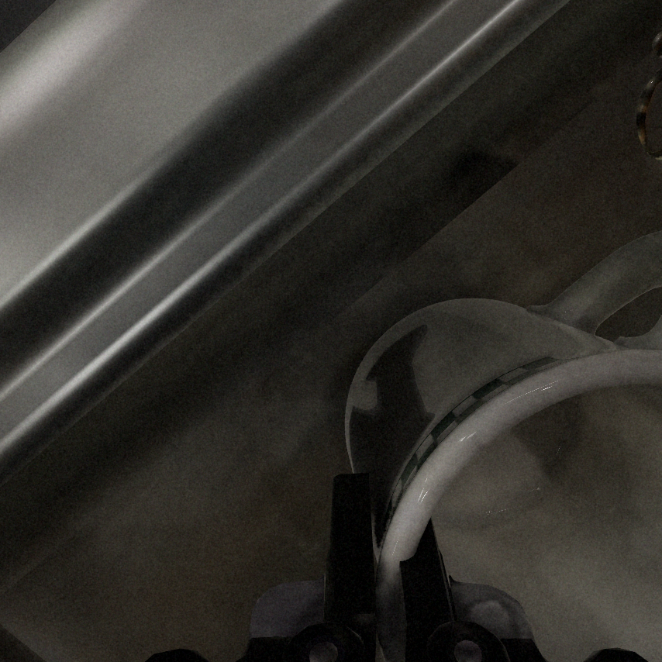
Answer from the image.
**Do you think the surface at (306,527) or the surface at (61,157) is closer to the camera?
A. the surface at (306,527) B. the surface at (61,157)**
B

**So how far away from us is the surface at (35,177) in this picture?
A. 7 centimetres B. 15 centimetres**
A

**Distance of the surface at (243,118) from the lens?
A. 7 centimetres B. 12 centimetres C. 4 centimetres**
A

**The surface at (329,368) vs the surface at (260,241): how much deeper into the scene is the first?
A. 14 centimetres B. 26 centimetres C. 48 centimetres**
A

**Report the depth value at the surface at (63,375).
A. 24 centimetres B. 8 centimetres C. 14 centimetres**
B

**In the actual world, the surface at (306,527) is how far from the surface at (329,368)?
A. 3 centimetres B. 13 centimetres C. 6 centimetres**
C

